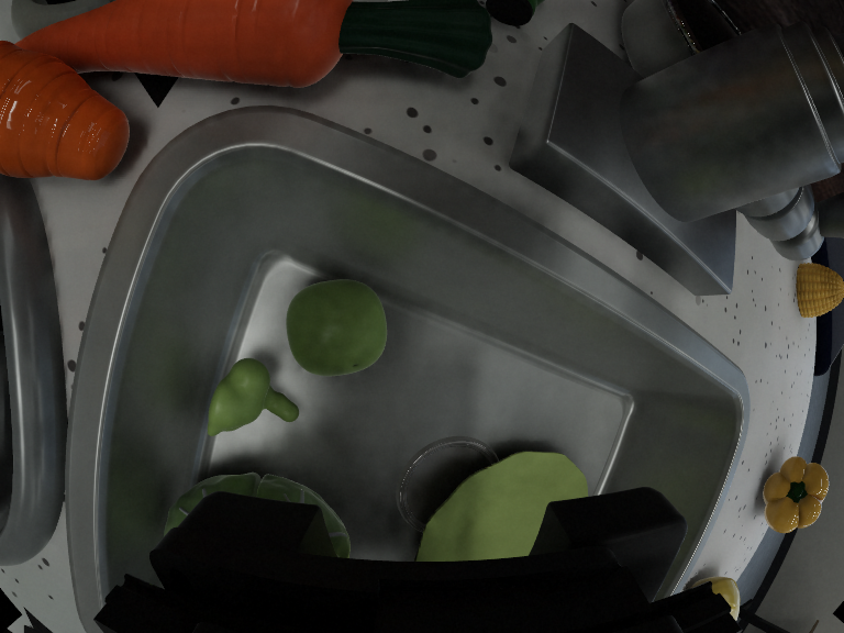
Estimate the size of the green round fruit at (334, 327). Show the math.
True span ≈ 3.3 cm
Opposite edges: (286, 336), (385, 319)
Apparent span = √((385 − 286)² + (336 − 319)²) = 100 px
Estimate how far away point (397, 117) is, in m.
0.08
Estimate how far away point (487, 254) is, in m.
0.09
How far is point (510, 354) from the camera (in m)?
0.16
